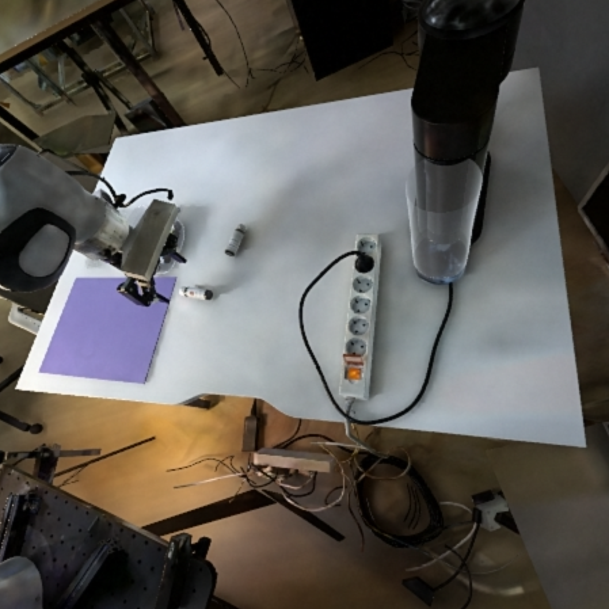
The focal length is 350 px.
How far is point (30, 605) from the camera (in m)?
0.57
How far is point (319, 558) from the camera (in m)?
1.22
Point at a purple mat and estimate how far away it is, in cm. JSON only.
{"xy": [95, 311], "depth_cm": 88.1}
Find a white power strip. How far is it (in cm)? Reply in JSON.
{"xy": [353, 339], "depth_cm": 64.2}
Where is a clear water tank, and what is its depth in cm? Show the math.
Position in the image: (431, 246)
Opposite edges: (411, 239), (471, 234)
Apparent span = √((471 − 411)² + (239 − 234)²) = 60 px
Physical span ≈ 9.1 cm
Depth = focal length × physical span ÷ apparent span = 350 × 9.1 ÷ 60 = 53.1 cm
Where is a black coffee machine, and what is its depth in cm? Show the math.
Position in the image: (452, 69)
Opposite edges: (412, 94), (494, 110)
Apparent span = √((494 − 412)² + (110 − 94)²) = 84 px
Physical span ≈ 10.6 cm
Depth = focal length × physical span ÷ apparent span = 350 × 10.6 ÷ 84 = 44.2 cm
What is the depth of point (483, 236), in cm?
67.9
